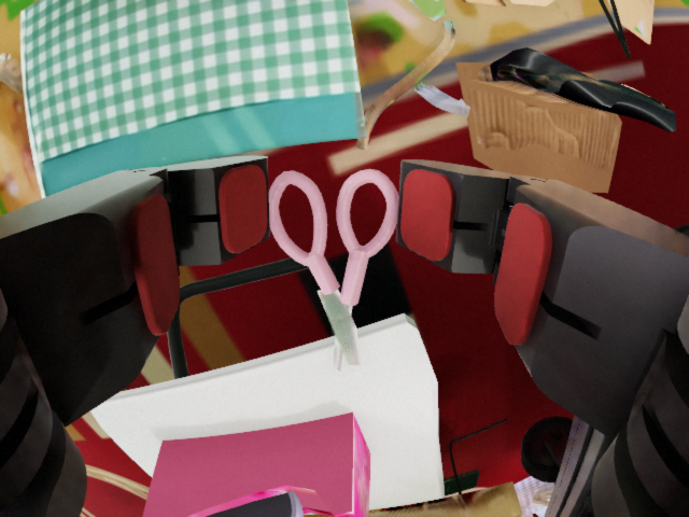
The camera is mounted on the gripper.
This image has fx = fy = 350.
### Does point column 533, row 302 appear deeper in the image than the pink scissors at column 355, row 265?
no

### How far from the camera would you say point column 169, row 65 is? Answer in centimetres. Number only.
22.8

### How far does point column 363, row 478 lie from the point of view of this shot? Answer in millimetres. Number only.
219

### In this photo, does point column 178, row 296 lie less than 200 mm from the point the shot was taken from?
yes

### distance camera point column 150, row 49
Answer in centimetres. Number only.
22.0

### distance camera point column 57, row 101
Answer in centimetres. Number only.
22.2

